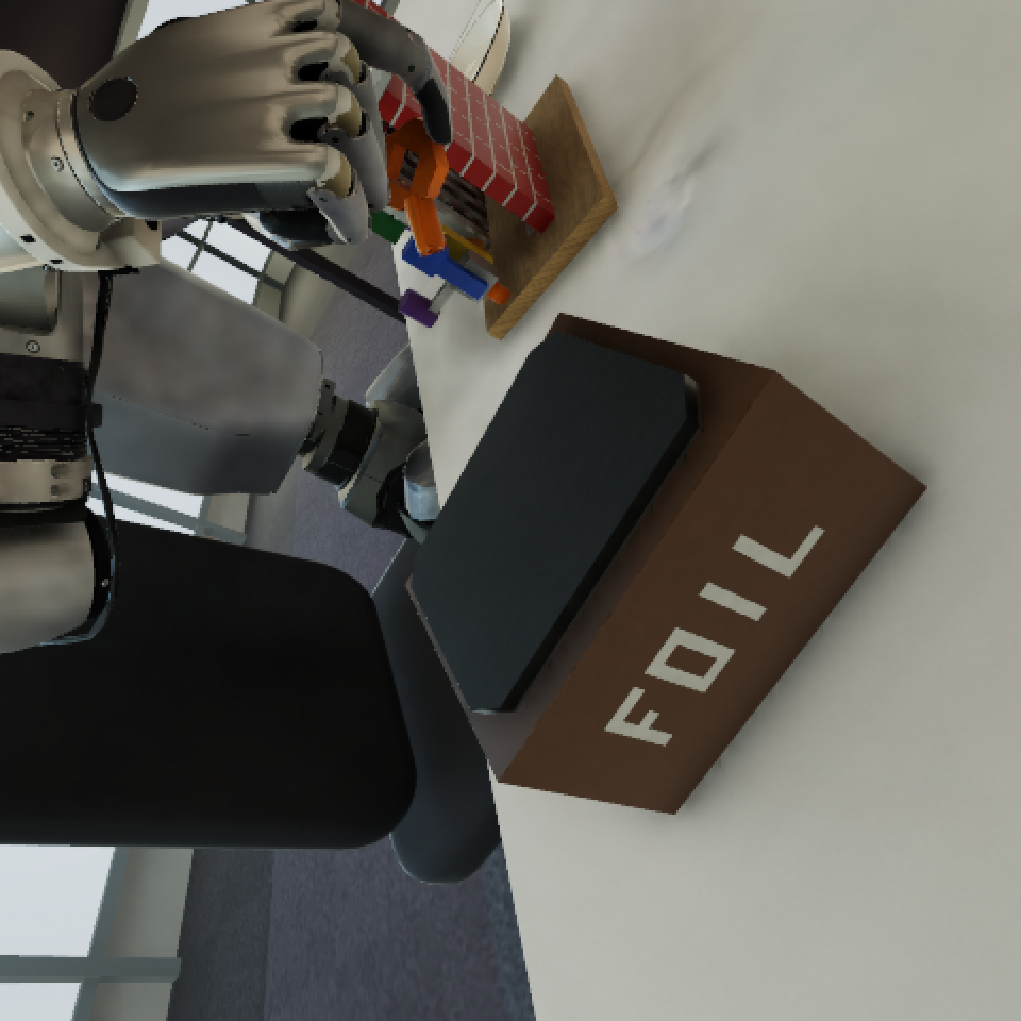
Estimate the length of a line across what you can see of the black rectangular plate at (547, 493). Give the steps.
Actual size ≈ 11.2 cm
Endpoints: (443, 654), (637, 357)
Size in pixels = √((637 - 443)² + (654 - 357)²) = 355 px
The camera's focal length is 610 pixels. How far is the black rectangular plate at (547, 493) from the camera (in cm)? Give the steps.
Distance = focal length · actual size / size in pixels = 610 · 11.2 / 355 = 19.2 cm
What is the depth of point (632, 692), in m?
0.172
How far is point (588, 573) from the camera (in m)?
0.161
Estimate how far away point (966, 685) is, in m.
0.153
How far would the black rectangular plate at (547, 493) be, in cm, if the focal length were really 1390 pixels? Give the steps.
Distance = focal length · actual size / size in pixels = 1390 · 11.2 / 355 = 43.9 cm
